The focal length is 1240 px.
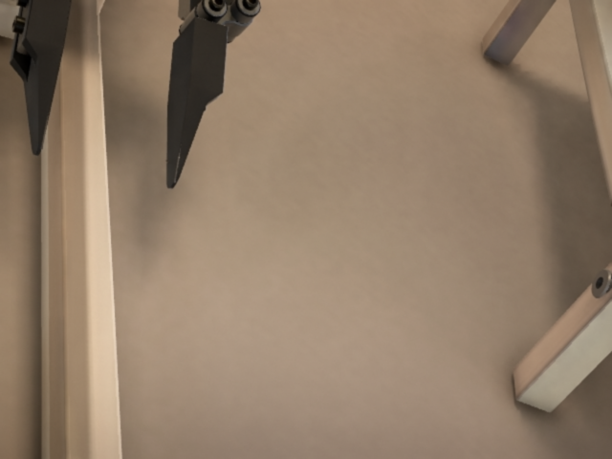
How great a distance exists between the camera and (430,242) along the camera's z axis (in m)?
0.522

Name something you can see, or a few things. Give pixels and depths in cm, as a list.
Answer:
- round grey metal fastener (600, 289): 44.0 cm

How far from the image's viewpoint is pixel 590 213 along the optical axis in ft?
1.952

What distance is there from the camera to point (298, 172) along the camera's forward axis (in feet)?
1.691

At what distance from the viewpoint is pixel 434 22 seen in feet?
2.159

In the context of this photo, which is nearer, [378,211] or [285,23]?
[378,211]

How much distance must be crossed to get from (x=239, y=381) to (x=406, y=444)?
6.4cm

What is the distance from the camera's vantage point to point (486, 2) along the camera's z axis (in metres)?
0.702

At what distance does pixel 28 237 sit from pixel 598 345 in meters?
0.208

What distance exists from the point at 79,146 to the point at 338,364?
0.121 metres

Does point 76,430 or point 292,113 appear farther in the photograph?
point 292,113

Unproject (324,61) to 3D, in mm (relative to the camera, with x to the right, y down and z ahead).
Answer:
(9, -79, 583)

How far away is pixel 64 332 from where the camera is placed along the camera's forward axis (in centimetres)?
35.7

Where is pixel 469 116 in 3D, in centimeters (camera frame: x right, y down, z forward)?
(8.1, -5.6, 60.8)

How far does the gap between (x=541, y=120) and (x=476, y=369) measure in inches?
7.90

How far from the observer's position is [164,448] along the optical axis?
387 mm

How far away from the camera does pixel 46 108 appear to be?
39.3 centimetres

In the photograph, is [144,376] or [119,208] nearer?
[144,376]
